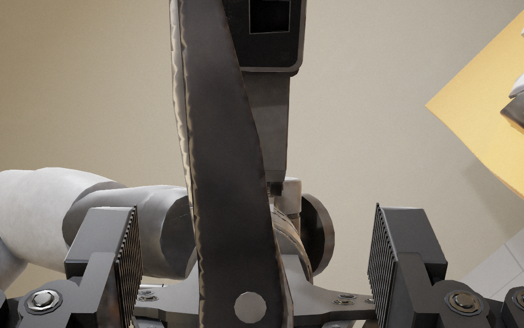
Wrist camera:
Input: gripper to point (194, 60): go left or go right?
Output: left
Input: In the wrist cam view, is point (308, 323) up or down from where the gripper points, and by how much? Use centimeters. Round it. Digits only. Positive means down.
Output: 5
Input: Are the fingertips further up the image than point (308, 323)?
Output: Yes
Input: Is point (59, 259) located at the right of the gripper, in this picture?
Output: No
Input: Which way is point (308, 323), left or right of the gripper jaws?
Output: right
